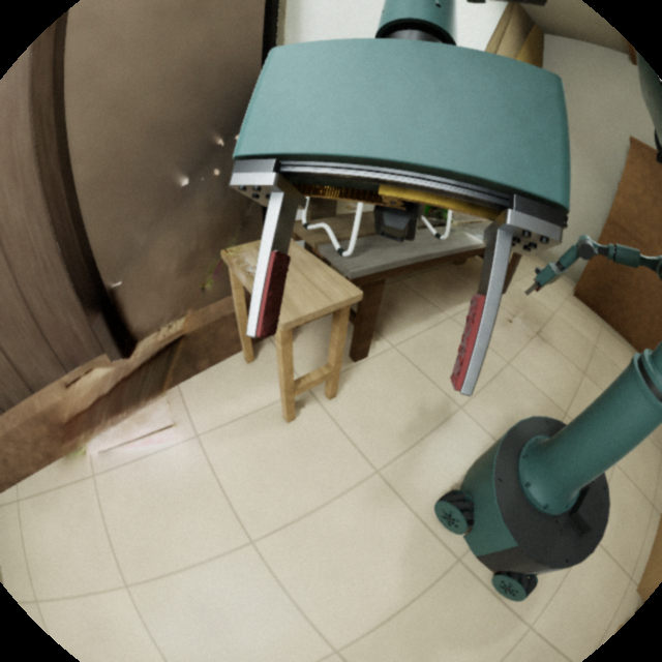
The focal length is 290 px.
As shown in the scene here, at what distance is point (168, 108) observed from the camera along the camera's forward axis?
50.7cm

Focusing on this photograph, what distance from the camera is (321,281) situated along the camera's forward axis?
2.425 ft

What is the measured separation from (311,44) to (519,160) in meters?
0.113

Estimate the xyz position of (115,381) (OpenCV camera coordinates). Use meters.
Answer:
(-0.735, 0.171, 0.773)

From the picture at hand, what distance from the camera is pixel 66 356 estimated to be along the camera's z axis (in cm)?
63.2

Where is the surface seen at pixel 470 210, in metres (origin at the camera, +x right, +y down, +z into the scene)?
(0.060, -0.052, 0.105)

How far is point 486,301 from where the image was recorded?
0.325ft

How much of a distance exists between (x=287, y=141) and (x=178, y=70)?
0.801 metres

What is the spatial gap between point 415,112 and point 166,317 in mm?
965

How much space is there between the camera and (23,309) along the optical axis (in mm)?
467

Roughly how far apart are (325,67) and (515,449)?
87.0cm

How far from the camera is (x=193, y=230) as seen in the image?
2.547 feet

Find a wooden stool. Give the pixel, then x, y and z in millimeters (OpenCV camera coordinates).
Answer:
(326, 293), at (-11, -93, 702)

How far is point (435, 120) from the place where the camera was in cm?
8.4

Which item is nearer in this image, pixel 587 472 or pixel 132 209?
pixel 587 472

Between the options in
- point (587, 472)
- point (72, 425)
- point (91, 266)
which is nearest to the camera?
point (587, 472)

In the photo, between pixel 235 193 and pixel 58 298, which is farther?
pixel 235 193

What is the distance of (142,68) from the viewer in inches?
15.17
